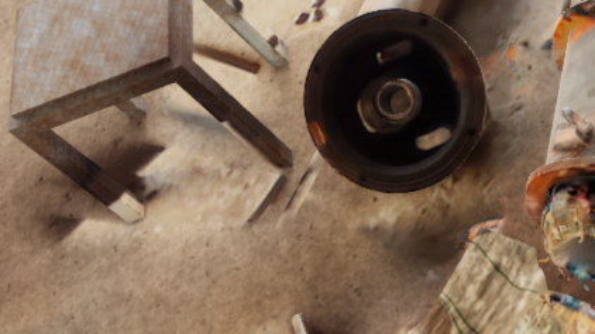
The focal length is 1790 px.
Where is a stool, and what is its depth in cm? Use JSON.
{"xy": [140, 33], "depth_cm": 256.3}
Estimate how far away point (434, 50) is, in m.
2.56
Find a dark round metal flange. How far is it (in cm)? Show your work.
Position in the image: (396, 55)
Endpoints: (330, 165), (459, 35)
Apparent span = √((459 - 330)² + (165 - 35)²) = 183 px
True span ≈ 26.1 cm
Distance = focal length × true span / apparent span = 1790 × 26.1 / 183 = 255.3 cm
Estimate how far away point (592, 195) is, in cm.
213.5
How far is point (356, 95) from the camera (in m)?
2.59
